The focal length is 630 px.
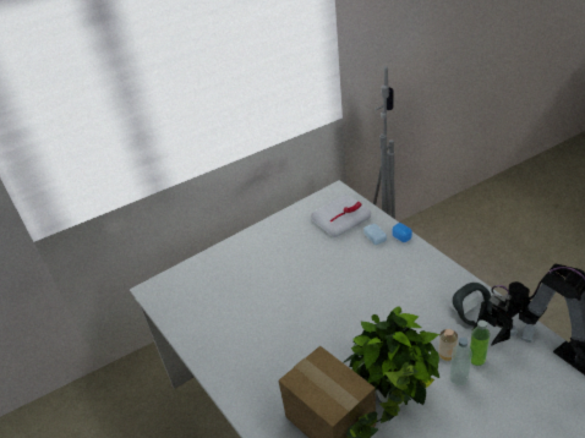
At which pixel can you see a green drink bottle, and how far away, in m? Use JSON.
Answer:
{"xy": [476, 349], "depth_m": 2.248}

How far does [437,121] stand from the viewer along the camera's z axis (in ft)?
12.47

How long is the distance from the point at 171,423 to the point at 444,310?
1.52 meters

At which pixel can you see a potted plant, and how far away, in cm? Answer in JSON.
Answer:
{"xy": [392, 359], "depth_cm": 202.6}

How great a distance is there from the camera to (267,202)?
135.75 inches

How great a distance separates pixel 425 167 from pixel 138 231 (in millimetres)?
1852

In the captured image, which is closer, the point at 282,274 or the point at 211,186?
the point at 282,274

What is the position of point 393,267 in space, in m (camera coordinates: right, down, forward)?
(0.448, 0.214, 2.758)

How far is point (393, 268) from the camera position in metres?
2.75

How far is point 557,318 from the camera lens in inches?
132.55

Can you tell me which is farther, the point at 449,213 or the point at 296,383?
the point at 449,213

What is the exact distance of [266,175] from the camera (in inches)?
131.65

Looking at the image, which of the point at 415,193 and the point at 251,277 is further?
the point at 415,193

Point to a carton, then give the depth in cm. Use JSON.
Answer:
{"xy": [321, 388], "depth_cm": 204.6}

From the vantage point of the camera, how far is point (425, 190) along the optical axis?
13.420 feet

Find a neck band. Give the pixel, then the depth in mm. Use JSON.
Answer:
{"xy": [460, 304], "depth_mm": 2429}

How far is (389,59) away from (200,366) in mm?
1904

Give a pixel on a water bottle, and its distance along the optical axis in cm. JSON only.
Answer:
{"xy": [457, 373], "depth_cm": 221.2}

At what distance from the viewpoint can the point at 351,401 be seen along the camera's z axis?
1.99 meters

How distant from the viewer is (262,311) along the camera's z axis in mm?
2644

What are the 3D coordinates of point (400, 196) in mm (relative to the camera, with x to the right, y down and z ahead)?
(694, -145, 3997)

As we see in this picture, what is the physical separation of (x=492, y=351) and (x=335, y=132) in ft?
5.09
